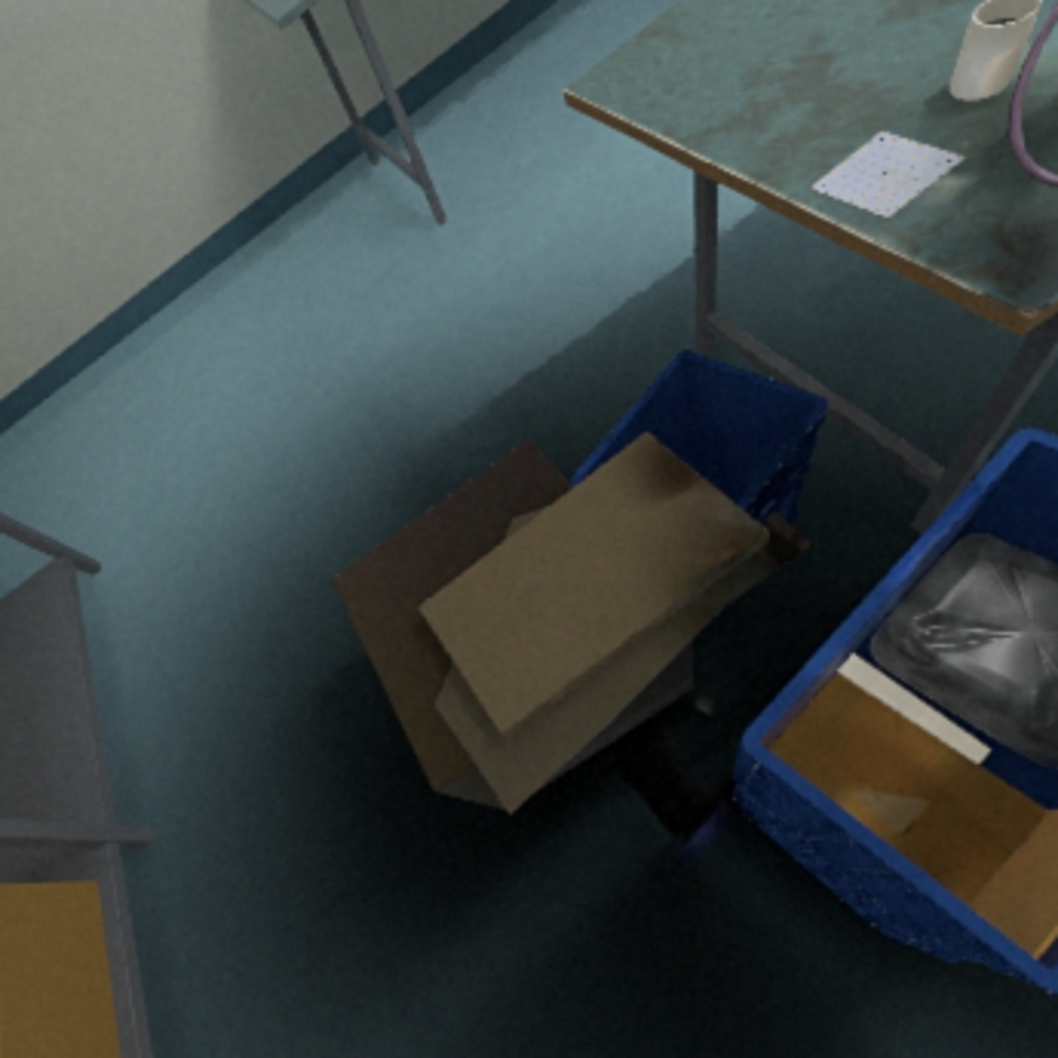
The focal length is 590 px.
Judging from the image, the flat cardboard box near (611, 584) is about 479 mm long.
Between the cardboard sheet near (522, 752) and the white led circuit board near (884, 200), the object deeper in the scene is the cardboard sheet.
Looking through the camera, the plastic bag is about 717 mm away.
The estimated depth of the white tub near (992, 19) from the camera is 624 mm.
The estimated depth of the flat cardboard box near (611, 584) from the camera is 889 mm.
